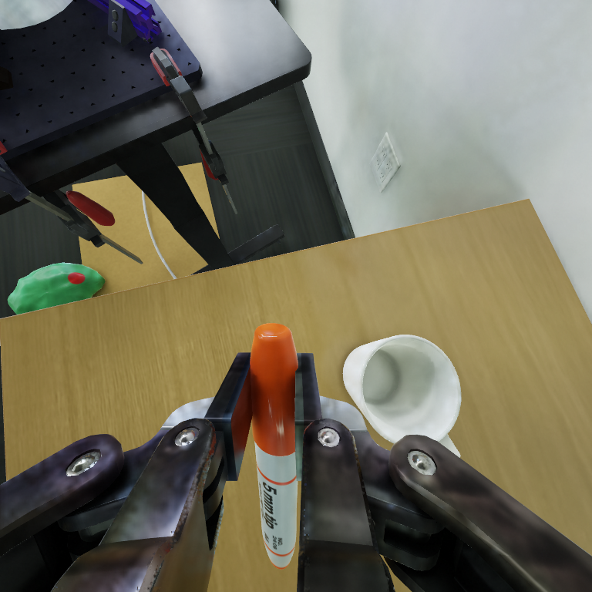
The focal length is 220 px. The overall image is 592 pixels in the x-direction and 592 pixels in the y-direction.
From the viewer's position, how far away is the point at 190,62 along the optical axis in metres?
0.285

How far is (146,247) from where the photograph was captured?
1.040m

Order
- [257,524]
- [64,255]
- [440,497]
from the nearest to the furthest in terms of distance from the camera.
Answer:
[440,497] → [257,524] → [64,255]

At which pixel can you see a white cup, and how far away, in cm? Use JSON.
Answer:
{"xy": [403, 370], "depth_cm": 26.9}

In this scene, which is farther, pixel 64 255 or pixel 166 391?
pixel 64 255

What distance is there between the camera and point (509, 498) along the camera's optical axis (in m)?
0.039

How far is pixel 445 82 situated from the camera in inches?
17.93

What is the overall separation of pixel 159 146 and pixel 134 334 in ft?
1.021

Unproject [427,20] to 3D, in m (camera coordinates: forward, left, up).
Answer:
(0.459, -0.271, 0.568)

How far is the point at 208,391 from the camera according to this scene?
0.267 m

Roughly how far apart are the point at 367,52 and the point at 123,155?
0.780 metres

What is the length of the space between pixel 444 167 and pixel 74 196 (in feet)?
2.317

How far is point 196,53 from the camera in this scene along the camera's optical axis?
301 mm

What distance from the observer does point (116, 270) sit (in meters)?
1.010

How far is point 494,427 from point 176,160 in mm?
1486

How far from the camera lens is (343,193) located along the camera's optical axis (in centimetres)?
103.2

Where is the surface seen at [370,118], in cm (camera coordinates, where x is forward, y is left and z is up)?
(71.2, -23.8, 56.8)

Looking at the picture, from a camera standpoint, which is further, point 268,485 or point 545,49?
point 545,49
